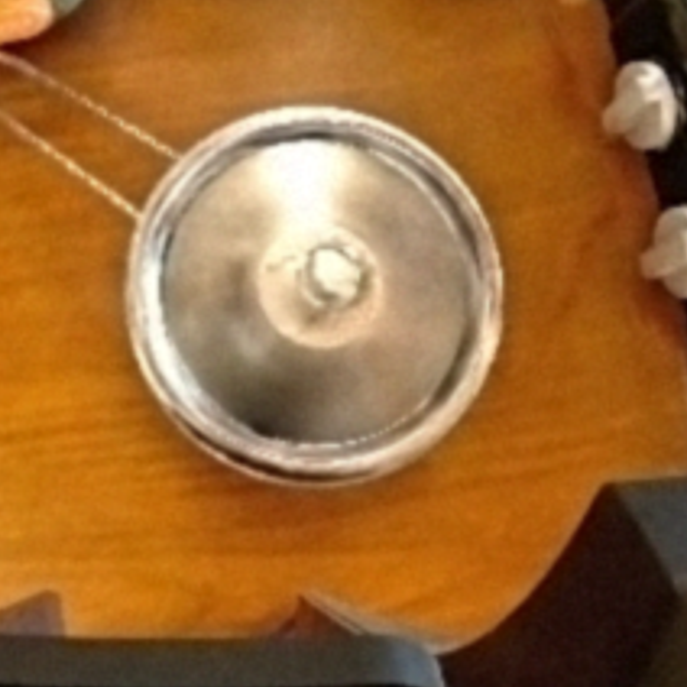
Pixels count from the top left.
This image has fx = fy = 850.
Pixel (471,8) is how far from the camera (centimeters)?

26.8 cm

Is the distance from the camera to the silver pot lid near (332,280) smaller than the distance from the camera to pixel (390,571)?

Yes

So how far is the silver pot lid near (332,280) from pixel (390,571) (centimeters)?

9.2 cm

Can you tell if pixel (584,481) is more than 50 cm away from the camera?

No

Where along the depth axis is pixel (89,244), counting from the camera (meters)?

0.236 m

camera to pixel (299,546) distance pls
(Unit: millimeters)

237 mm

